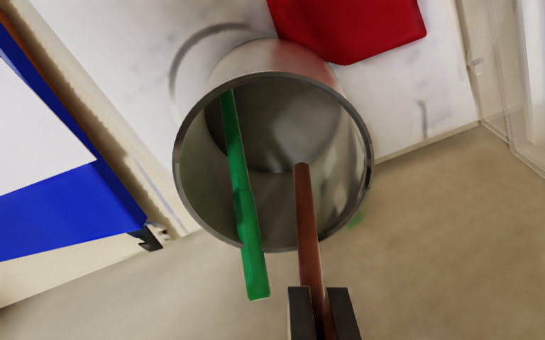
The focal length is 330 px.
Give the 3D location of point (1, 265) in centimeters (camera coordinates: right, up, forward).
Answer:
(-24.8, -8.7, 30.6)

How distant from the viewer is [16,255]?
26.2 cm

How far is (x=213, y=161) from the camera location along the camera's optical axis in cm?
20.8

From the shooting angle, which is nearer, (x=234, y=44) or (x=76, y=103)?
(x=234, y=44)

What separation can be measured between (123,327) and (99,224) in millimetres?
77

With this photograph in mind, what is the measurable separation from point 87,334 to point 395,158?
270 millimetres

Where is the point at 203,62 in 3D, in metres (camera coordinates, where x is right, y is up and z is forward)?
(-0.043, 0.067, 0.209)

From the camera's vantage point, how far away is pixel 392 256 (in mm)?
186

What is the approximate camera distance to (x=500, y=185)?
192mm

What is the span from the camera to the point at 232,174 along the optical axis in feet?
0.564

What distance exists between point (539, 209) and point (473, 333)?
7.7cm

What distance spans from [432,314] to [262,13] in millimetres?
180

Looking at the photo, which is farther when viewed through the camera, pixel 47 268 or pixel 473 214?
pixel 47 268

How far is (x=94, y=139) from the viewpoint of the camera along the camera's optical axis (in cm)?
23.9

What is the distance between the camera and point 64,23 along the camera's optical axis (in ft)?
0.649

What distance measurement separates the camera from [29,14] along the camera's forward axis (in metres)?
0.196

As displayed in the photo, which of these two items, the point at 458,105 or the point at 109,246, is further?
the point at 109,246

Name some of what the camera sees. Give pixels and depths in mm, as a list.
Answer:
- blue folder [96, 202]: 234 mm
- green stick [237, 175]: 170 mm
